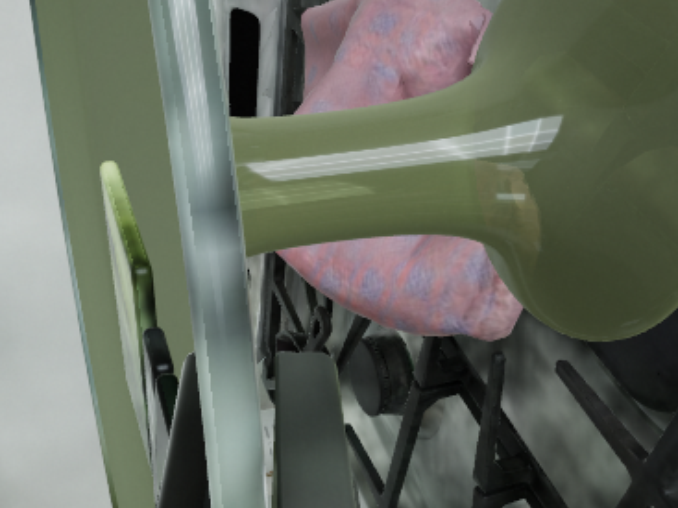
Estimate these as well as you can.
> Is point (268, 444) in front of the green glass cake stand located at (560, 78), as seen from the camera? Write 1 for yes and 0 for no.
0
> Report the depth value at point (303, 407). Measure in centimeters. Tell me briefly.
In camera coordinates, point (303, 407) has a depth of 7.9 centimeters.
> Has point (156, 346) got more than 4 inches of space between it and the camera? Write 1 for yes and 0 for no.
1
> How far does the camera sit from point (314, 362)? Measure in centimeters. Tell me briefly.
Along the camera's viewing axis, point (314, 362) is 8.7 centimeters out.
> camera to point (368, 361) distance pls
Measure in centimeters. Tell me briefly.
From the viewpoint of this photo, point (368, 361) is 63.1 centimeters away.
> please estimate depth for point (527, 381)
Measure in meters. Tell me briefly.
The distance from the camera to point (527, 381) is 0.502 meters.
